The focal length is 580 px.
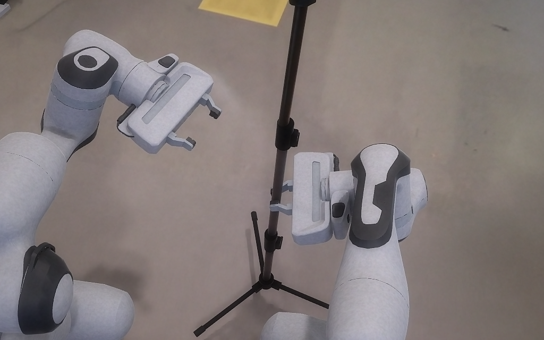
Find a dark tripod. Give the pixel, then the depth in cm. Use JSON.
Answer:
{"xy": [284, 135], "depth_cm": 97.9}

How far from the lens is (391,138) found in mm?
1862

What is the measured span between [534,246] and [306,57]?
0.970m

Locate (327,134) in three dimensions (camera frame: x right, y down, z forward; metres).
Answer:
(0.177, -0.113, 1.857)

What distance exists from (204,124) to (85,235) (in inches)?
20.02

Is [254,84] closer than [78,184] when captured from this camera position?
No

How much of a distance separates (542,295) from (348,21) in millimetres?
1188

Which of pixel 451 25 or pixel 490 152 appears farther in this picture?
pixel 451 25

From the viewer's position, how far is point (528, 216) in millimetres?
1712

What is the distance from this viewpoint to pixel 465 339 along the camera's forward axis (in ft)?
4.828

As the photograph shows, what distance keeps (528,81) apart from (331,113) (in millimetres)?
742

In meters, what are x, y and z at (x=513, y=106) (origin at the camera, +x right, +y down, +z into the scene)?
(0.824, -0.216, 1.984)

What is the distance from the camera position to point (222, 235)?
161.1cm

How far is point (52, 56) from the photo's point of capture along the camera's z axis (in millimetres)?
1994

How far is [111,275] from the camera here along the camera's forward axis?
1518mm

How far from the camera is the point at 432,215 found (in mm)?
1693

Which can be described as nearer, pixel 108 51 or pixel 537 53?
pixel 108 51

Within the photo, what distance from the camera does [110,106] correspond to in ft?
6.145
